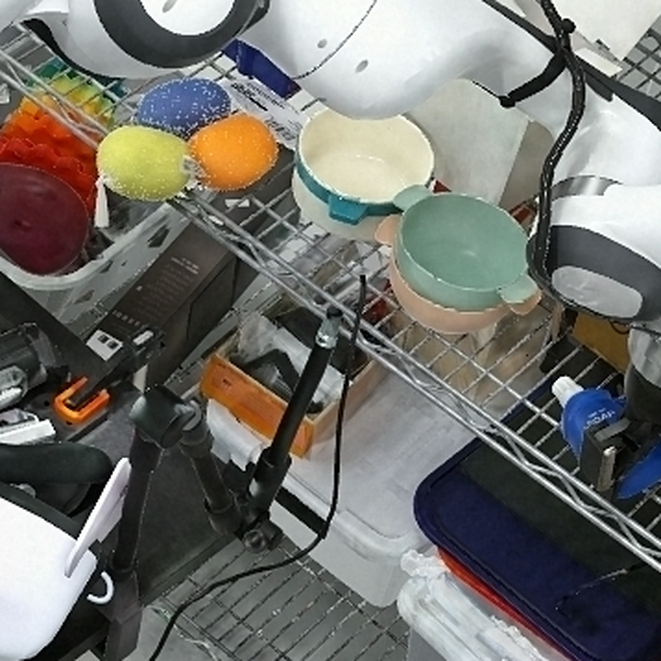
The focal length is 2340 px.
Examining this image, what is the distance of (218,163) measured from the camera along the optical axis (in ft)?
6.889

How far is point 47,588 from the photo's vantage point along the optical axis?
1.640m

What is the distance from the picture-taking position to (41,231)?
2606 mm

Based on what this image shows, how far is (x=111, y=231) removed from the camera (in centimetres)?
275.1

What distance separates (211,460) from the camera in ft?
5.551

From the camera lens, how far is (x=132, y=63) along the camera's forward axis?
1.563 metres

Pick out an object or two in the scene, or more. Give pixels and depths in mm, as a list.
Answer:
- green bowl [458,257]: 2095 mm

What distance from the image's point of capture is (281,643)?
2.705m

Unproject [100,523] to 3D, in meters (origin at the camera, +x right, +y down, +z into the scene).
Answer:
(-0.164, 0.138, 1.673)

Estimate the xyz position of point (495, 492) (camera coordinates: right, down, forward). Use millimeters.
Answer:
(172, 168, 2429)

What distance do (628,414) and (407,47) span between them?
15.47 inches

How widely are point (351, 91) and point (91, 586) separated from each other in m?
0.440

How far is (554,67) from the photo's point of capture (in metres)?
1.743
